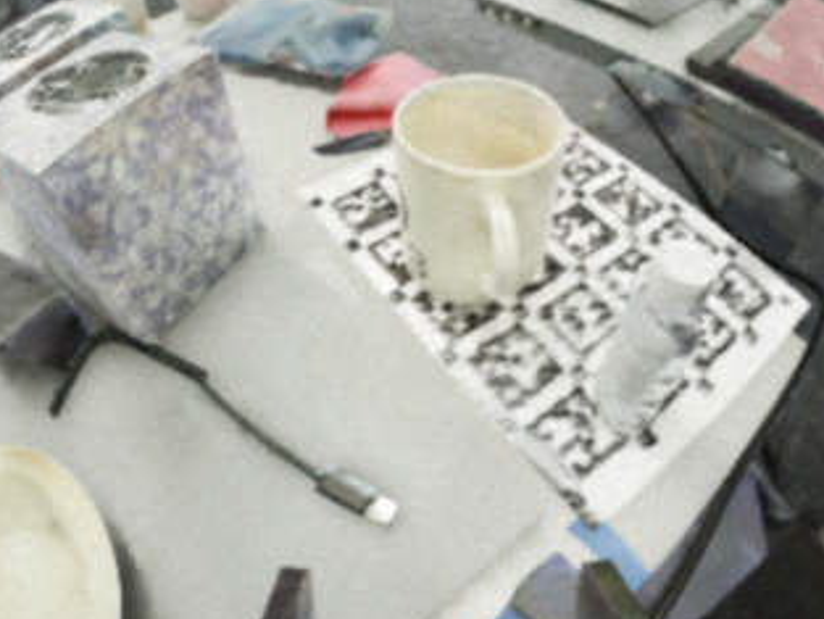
What's the left-right separation from the fingertips to the floral tissue box seen at 98,156? About 5.7 in to the left, I think.
In image space from the wrist cam, does the gripper go up or down toward the cream mug seen at 451,201? Camera frame says up.
Tell me whether point 219,454 is left or right of the end effector. Hmm, left.
Please estimate how far the small bottle seen at 641,383 lies ahead of the gripper tips along its pointing axis. The small bottle seen at 641,383 is 4.1 in ahead.
can u tell if the small bottle seen at 641,383 is left or right of gripper Right for the small bottle seen at 641,383.
Does aligning the hand with point 738,314 involve moving right? yes
how much up/down does the arm need to go, in the gripper's own frame, to face the floral tissue box seen at 98,156 straight on Target offset 4.6 in up.
Up or down, and how much, to bring the fingers in line with the small bottle seen at 641,383 in the wrist camera picture? Target offset 0.9 in up.
